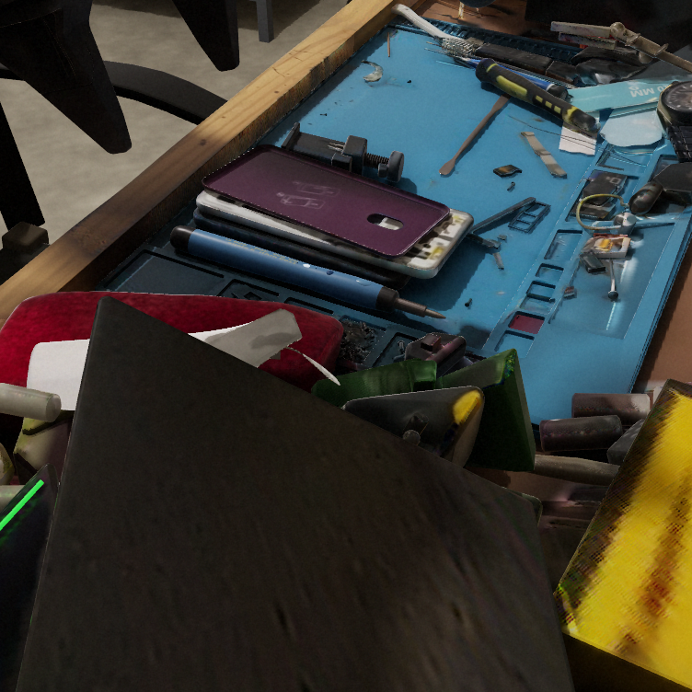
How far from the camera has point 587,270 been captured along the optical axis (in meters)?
0.631

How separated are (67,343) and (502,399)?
0.606 ft

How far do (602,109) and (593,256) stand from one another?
198 mm

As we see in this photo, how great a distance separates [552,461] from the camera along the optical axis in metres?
0.475

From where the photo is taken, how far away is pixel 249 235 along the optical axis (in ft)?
2.092

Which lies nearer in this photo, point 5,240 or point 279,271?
point 279,271

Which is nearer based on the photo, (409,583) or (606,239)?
(409,583)

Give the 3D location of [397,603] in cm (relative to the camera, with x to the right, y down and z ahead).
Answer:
(1.2, 6.2, 25.1)

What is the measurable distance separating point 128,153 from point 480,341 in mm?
1885

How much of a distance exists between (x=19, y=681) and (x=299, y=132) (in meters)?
0.552

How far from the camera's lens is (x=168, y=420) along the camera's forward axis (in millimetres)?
287

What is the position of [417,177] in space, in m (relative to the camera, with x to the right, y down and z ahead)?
(0.049, -0.116, 0.717)

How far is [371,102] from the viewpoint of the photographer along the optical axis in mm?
798

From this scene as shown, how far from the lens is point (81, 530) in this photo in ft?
0.834

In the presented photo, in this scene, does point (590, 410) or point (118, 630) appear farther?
point (590, 410)

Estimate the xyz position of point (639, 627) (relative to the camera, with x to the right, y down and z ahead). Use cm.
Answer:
(7.3, 7.0, 26.1)

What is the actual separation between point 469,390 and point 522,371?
0.512 ft

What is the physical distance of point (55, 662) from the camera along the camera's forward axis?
0.743 ft

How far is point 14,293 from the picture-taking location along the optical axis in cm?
57.0

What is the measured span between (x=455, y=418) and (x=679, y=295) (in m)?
0.272

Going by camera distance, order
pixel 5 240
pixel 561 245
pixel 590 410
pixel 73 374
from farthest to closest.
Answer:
pixel 5 240, pixel 561 245, pixel 590 410, pixel 73 374

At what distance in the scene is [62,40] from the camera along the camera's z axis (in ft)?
1.250

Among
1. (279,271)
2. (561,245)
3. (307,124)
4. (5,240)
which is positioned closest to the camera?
(279,271)
